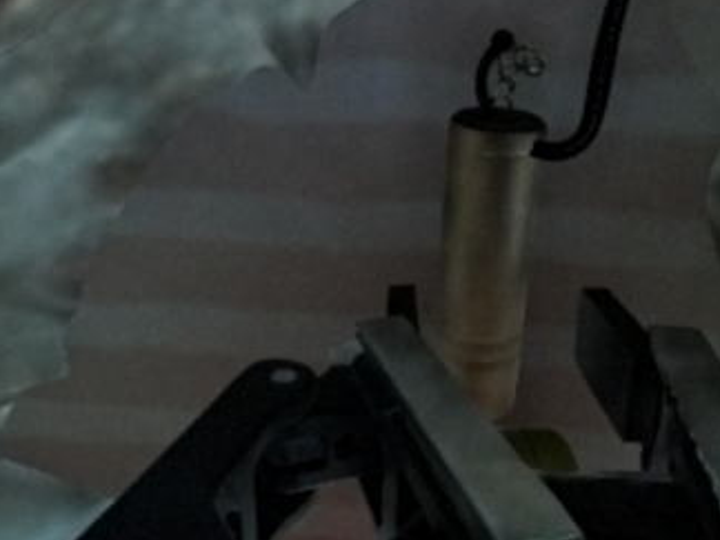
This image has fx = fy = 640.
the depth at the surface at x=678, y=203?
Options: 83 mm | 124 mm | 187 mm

187 mm

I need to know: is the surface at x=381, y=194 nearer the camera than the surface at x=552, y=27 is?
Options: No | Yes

No

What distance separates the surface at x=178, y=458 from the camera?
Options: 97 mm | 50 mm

97 mm

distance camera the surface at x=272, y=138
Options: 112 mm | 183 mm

183 mm

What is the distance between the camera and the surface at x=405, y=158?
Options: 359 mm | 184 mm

184 mm

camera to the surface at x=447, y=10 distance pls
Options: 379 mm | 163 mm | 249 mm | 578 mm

163 mm

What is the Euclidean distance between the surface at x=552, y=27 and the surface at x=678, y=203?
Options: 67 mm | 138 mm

67 mm

